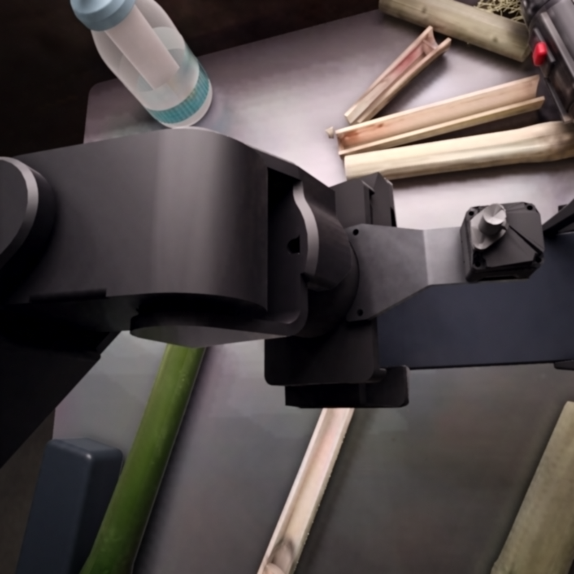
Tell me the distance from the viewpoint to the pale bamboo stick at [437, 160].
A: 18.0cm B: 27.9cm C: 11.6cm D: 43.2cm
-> D
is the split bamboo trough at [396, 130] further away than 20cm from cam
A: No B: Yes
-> B
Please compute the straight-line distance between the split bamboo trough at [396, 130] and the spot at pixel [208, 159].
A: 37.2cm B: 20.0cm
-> A
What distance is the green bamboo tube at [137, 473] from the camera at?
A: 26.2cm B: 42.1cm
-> B
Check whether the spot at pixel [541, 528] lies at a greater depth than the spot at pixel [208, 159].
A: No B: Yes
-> B
